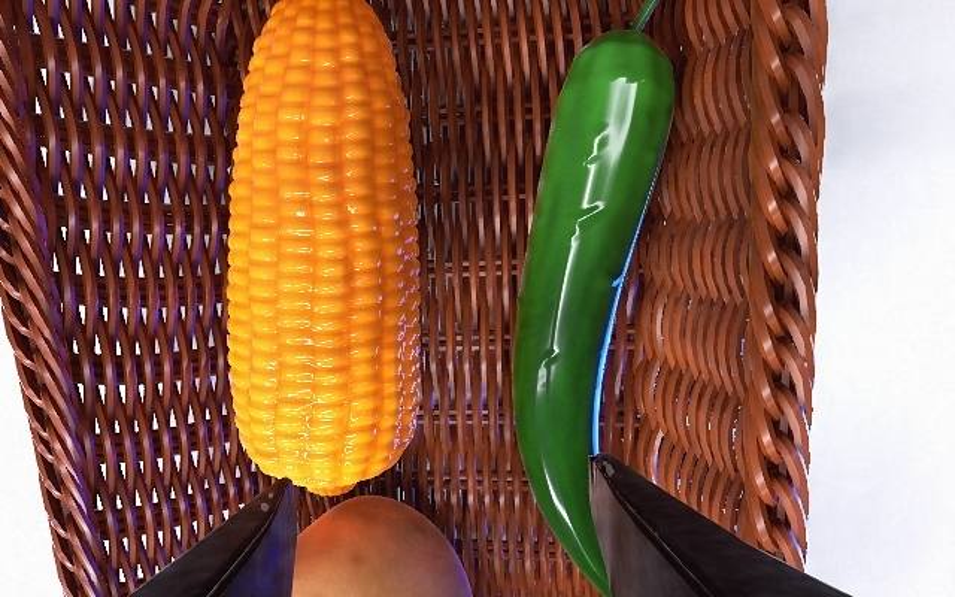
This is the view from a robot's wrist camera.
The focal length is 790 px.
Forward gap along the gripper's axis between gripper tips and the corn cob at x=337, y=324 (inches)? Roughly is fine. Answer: 3 in
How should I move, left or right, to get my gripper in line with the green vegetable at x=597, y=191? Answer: Right
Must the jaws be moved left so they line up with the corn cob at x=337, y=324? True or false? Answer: True
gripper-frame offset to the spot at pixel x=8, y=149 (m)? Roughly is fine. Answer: Left by 0.10 m, then up by 0.05 m, then forward by 0.08 m
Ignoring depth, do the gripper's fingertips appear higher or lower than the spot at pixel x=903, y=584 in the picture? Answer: Higher
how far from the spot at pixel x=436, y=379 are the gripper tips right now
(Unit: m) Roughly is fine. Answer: 0.11 m
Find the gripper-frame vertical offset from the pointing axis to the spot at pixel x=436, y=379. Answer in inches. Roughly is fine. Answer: Down by 1 in
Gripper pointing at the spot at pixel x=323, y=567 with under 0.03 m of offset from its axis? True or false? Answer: False
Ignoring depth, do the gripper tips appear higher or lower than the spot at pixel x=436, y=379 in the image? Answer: Lower
